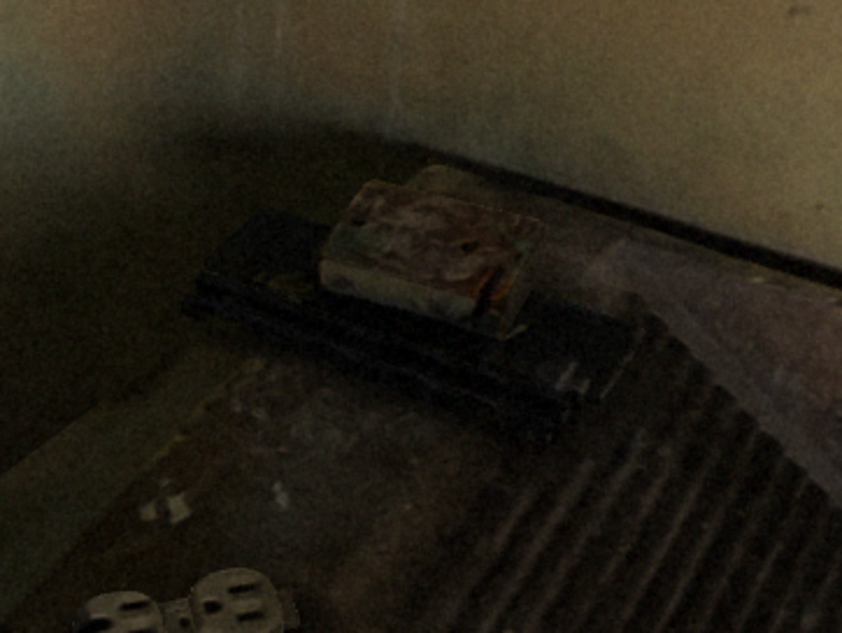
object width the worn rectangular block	9.1 centimetres
